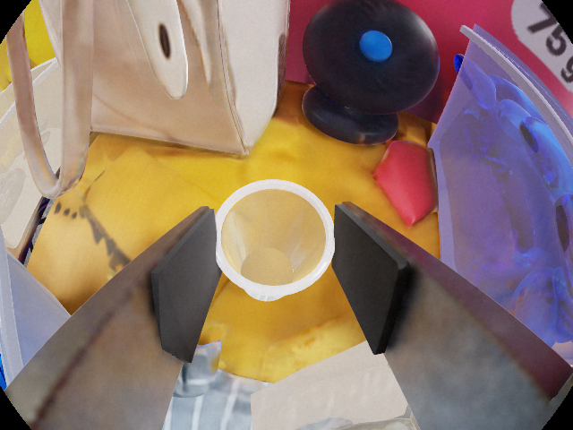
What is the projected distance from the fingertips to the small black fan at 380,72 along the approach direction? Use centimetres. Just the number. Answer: 10
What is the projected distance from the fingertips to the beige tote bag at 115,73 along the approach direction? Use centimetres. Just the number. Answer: 4
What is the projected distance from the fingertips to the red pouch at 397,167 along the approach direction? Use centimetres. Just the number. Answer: 10
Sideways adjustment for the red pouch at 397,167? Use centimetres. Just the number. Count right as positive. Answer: 11
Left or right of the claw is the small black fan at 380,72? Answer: right
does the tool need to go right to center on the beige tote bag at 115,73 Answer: no
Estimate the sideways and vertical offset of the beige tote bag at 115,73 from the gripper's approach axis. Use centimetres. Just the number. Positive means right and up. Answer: -11, 10
